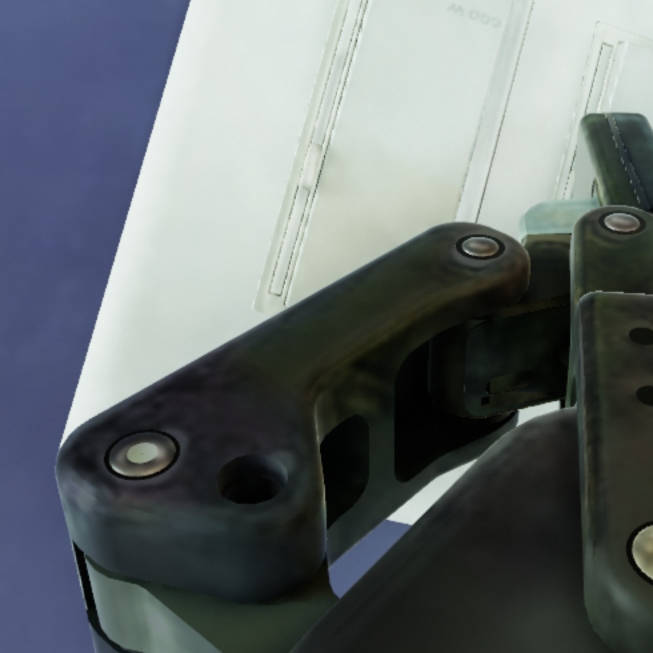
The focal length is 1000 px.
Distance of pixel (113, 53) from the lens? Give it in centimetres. It's 17.0 centimetres away.
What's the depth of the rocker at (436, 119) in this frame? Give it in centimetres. It's about 17.1 centimetres away.
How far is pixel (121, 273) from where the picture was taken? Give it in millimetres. Depth: 168 millimetres.
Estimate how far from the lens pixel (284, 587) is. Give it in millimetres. Depth: 86 millimetres.
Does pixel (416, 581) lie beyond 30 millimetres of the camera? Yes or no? yes
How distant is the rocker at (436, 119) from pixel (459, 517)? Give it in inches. Just about 4.0 inches.
